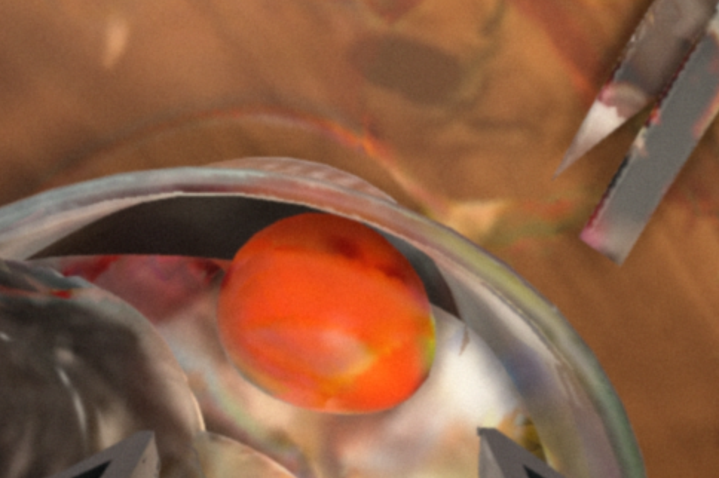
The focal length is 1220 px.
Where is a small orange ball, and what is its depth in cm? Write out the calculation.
Location: (342, 281)
Endpoints: (220, 286), (436, 340)
Span in pixels = sqrt((436 - 220)^2 + (340 - 286)^2) = 223 px
Physical span ≈ 3.1 cm
Distance = focal length * physical span / span in pixels = 1220 * 3.1 / 223 = 17.0 cm
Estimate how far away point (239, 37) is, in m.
0.226
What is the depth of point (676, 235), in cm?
24.0
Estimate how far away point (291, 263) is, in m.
0.164
